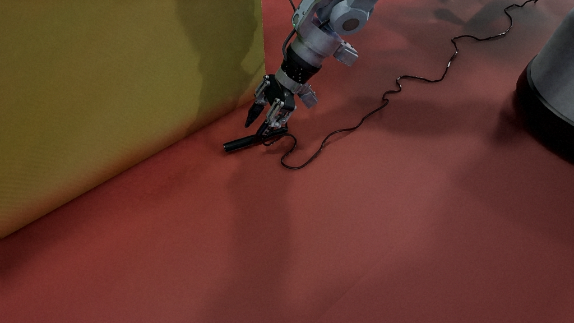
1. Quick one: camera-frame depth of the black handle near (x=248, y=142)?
It's 27.7 in away.
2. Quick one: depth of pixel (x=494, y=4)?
It's 42.0 in away.
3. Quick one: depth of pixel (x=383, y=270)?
It's 22.1 in away.
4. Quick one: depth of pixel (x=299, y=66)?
It's 22.1 in away.
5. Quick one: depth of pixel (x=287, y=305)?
It's 20.7 in away.
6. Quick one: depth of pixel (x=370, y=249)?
It's 22.9 in away.
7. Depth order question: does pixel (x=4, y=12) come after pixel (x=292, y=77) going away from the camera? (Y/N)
N
